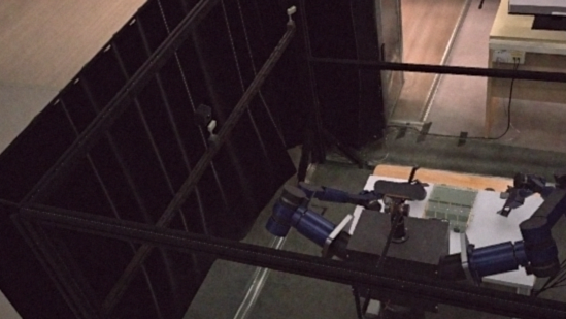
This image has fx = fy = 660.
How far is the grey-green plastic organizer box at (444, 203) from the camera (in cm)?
287.5
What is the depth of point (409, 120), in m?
4.482
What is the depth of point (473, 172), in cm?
395.9
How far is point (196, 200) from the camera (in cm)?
328.8
